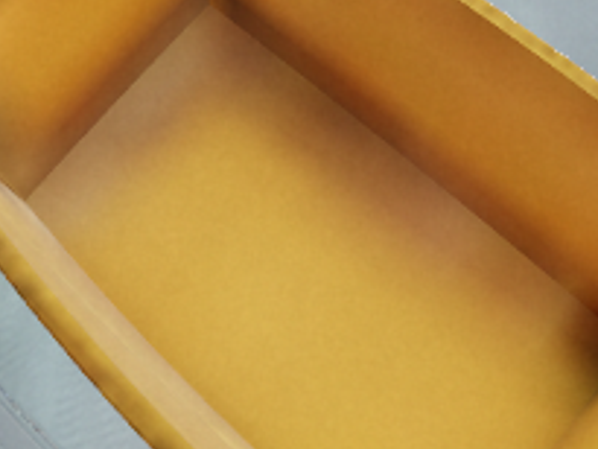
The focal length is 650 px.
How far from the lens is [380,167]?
24.0 cm

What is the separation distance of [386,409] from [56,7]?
0.556 feet

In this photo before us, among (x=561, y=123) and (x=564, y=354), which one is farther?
(x=564, y=354)

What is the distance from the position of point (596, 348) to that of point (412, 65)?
121 millimetres

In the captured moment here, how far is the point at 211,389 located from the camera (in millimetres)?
209

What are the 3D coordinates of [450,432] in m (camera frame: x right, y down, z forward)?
(0.050, 0.070, 0.206)

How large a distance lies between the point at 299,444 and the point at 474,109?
0.391 ft

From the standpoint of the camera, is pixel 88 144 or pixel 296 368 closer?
pixel 296 368

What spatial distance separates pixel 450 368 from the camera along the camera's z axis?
21.4 cm

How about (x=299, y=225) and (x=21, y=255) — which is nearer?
(x=21, y=255)

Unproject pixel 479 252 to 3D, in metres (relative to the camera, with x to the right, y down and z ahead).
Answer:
(0.065, 0.011, 0.229)

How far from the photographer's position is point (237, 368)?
212mm

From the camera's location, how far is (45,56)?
0.198 m

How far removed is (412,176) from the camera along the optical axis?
0.784ft

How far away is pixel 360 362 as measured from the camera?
21.4cm

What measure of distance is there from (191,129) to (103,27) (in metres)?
0.052

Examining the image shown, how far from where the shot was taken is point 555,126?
6.94 inches
